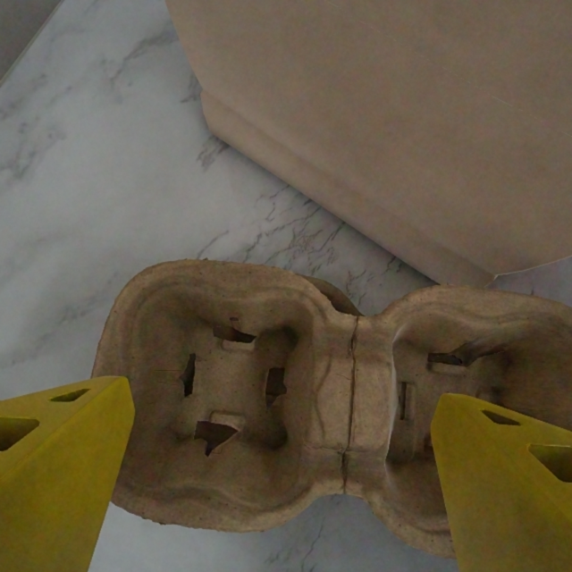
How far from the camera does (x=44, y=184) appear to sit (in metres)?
0.279

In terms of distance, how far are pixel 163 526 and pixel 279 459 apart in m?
0.109

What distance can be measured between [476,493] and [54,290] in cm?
27.4

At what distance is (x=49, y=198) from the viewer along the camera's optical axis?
0.908 ft

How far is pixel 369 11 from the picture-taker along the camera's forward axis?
0.113 metres

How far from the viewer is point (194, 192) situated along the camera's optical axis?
0.276 m

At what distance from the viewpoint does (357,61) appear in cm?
13.3

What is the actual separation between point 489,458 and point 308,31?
0.452ft

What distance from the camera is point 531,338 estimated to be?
7.06 inches

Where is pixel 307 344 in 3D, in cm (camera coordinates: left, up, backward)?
(-1.0, -2.7, -18.0)

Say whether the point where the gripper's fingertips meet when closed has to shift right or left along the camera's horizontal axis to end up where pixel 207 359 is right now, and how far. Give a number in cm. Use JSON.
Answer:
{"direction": "left", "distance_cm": 4.0}

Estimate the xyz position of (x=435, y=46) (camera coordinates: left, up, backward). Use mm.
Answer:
(-42, 67, -110)

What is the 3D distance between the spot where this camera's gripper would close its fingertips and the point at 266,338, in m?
0.110

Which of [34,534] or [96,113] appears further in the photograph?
[96,113]

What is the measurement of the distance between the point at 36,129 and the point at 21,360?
0.167 m

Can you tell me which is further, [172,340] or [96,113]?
[96,113]

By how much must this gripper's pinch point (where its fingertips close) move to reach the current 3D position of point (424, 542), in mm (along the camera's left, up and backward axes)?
(-53, -72, -53)

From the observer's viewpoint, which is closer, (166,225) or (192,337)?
(192,337)

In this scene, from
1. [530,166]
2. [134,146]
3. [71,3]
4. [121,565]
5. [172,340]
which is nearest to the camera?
[530,166]

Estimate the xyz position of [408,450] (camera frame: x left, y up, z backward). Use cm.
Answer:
(-6.1, -8.2, -19.4)

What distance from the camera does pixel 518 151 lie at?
12.6cm

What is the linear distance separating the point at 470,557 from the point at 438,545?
9.2cm

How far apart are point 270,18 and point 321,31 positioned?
0.90 inches

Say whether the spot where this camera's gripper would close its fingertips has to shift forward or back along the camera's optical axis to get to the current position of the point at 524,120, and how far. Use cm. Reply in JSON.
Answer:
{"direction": "forward", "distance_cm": 1.9}

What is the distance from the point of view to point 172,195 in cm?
27.6

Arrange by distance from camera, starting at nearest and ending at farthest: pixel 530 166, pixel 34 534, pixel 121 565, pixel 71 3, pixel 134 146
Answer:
pixel 34 534 < pixel 530 166 < pixel 121 565 < pixel 134 146 < pixel 71 3

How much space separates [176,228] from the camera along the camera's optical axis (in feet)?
0.890
